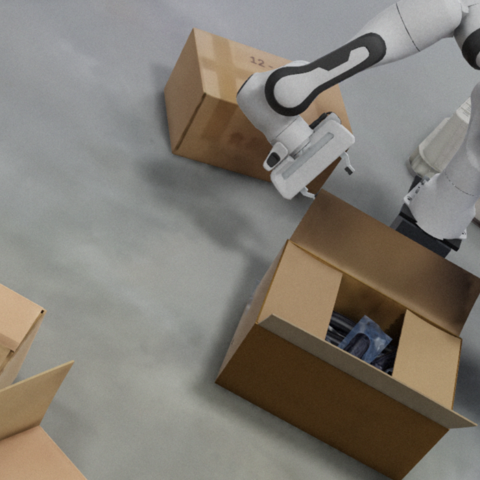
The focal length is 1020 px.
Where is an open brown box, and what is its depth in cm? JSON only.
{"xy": [282, 364], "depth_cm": 201.0}
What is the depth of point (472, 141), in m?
2.385
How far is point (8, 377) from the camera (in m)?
1.756
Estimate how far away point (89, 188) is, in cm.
233.0
